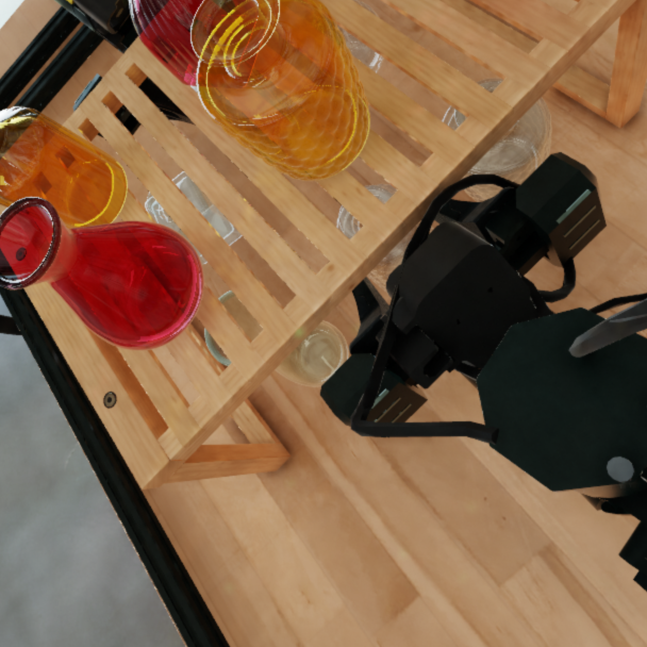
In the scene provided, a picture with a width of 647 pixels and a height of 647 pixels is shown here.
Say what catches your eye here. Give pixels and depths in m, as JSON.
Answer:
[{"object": "yellow vase", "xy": [256, 87], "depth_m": 0.246}]

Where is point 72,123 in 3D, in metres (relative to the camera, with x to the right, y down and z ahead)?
(-0.182, -0.146, 0.401)

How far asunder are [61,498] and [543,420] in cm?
154.7

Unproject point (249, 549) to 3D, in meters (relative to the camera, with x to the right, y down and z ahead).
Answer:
(-0.060, 0.180, 0.475)

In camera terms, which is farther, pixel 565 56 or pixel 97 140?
pixel 97 140

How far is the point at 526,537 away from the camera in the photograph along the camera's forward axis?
0.405 metres

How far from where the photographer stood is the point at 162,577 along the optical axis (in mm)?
481

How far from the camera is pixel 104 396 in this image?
34.5cm

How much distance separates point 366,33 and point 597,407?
244 mm

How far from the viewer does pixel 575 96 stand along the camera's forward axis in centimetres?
43.4

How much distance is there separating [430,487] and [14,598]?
1478 mm

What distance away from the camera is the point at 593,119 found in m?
0.433

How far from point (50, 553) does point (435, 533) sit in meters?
1.364

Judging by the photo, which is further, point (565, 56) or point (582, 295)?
point (582, 295)

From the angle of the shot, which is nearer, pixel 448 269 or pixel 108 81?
pixel 448 269

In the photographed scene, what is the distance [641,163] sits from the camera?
0.416 metres

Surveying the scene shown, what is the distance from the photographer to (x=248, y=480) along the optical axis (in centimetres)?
48.6

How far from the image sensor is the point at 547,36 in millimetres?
284
